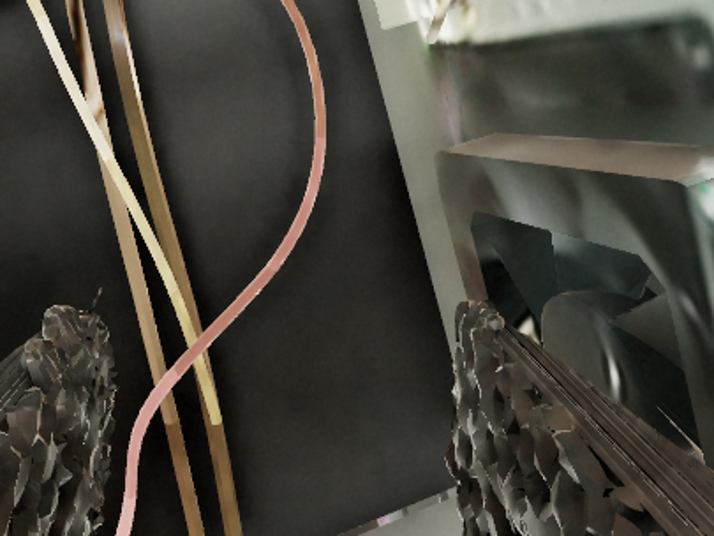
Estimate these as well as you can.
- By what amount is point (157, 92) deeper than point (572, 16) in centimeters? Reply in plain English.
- Approximately 7.8cm.
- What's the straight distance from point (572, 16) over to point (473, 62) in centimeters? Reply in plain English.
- 4.0cm
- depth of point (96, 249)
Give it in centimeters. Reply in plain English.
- About 21.2cm.
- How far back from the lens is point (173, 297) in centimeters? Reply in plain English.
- Depth: 20.8cm.
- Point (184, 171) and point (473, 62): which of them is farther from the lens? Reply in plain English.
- Point (184, 171) is the more distant one.
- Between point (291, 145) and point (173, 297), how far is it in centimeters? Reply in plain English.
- Roughly 5.4cm.
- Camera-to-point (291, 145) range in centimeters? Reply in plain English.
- 22.4cm, roughly.
